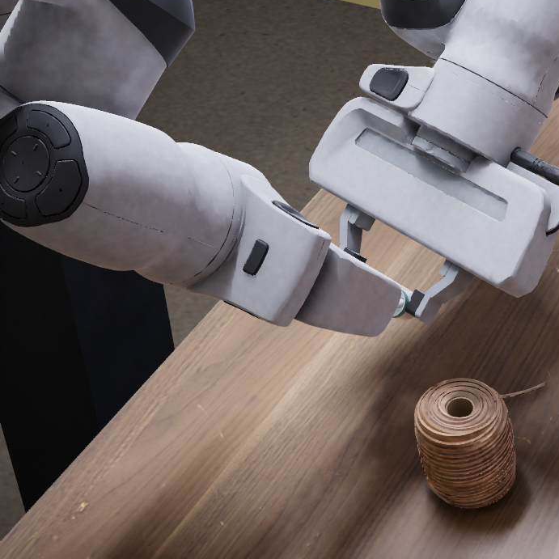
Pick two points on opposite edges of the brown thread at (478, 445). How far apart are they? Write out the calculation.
True size ≈ 9.3 cm
Opposite edges: (476, 508), (481, 381)
Size in pixels = sqrt((481 - 476)^2 + (508 - 381)^2) = 127 px
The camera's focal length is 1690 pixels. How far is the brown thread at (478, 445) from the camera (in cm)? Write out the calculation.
Distance = focal length * true size / size in pixels = 1690 * 9.3 / 127 = 123.8 cm
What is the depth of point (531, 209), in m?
1.133
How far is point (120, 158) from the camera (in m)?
0.937
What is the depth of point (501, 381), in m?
1.315
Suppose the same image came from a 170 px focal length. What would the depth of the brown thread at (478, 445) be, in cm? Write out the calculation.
Distance = focal length * true size / size in pixels = 170 * 9.3 / 127 = 12.4 cm
